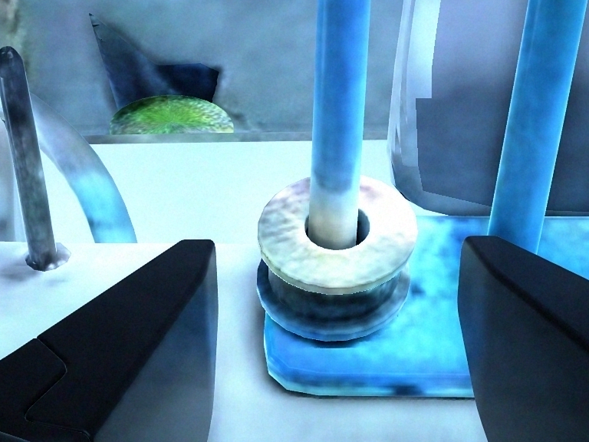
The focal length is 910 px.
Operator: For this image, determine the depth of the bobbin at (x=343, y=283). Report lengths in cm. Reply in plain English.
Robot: The bobbin at (x=343, y=283) has a depth from the camera of 11.9 cm.
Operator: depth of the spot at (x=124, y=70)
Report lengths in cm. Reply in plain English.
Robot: In camera coordinates, the spot at (x=124, y=70) has a depth of 76.6 cm.
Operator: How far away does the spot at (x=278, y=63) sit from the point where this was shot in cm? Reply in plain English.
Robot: Measured from the camera, the spot at (x=278, y=63) is 81.4 cm away.
